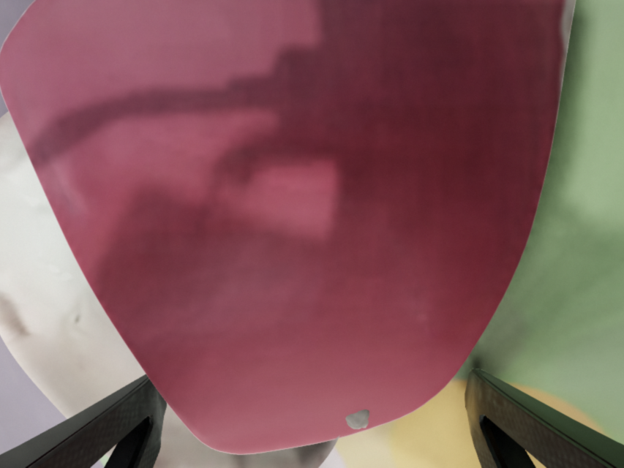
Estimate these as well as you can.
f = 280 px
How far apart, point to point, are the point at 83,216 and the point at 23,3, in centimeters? I'd say 9.3 centimeters.
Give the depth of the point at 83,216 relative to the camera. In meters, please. Roughly 0.067 meters.
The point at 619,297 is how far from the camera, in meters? Estimated at 0.076 meters.
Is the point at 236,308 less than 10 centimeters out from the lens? yes
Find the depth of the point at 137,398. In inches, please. The camera is 2.9 inches from the point at 137,398.
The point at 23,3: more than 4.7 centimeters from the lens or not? yes
